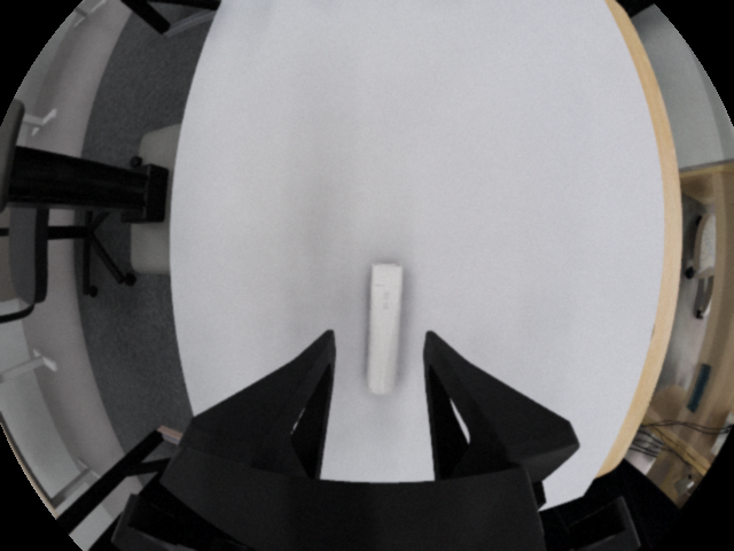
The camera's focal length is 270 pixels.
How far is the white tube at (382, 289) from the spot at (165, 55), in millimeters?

1525 mm

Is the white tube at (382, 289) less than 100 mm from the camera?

nope

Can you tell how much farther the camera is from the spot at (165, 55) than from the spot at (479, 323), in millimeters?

540 mm

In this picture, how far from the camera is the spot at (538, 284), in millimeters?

183 mm

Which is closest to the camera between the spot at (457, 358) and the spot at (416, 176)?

the spot at (457, 358)

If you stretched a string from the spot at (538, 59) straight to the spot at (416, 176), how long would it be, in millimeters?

179 mm

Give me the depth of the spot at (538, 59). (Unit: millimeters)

158 mm

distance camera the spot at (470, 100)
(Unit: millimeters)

168 mm

